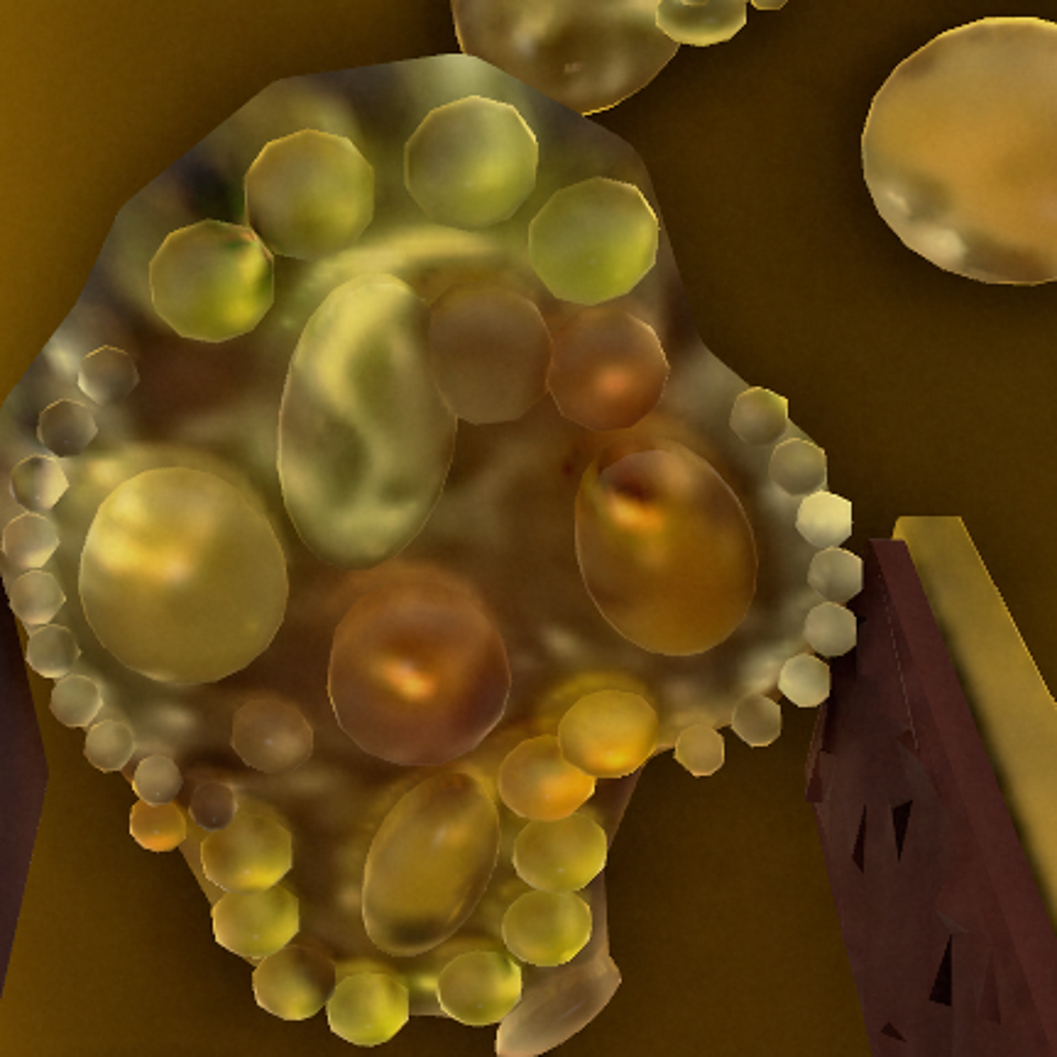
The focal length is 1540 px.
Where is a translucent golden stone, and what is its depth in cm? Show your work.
Pixel: (982, 182)
Opposite edges: (1012, 17), (1012, 283)
Span in the image = 283 - 17 = 266 px
Real span ≈ 1.7 cm
Distance = focal length × real span / span in the image = 1540 × 1.7 / 266 = 9.8 cm
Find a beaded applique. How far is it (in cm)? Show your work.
Pixel: (519, 568)
Opposite edges: (99, 768), (723, 364)
Span in the image = √((723 - 99)² + (768 - 364)²) = 743 px
Real span ≈ 4.4 cm
Distance = focal length × real span / span in the image = 1540 × 4.4 / 743 = 9.1 cm
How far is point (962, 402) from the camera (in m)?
0.110
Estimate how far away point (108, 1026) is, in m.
0.119
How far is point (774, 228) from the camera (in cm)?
10.7
